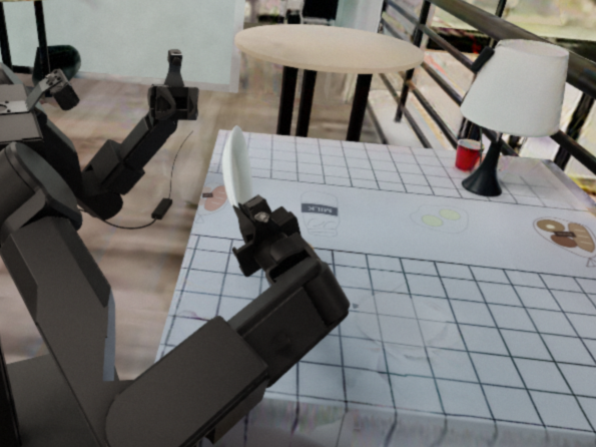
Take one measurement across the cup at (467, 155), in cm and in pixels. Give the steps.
True size ≈ 9.7 cm
Edges: (465, 172), (470, 139)
Apparent size = √((470 − 465)² + (172 − 139)²) = 33 px
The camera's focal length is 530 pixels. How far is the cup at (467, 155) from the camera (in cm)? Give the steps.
Depth = focal length × true size / apparent size = 530 × 9.7 / 33 = 155.8 cm
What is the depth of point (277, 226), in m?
0.729
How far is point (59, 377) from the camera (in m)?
1.436
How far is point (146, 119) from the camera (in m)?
1.242
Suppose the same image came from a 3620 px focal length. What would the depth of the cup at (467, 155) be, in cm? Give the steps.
Depth = focal length × true size / apparent size = 3620 × 9.7 / 33 = 1064.1 cm
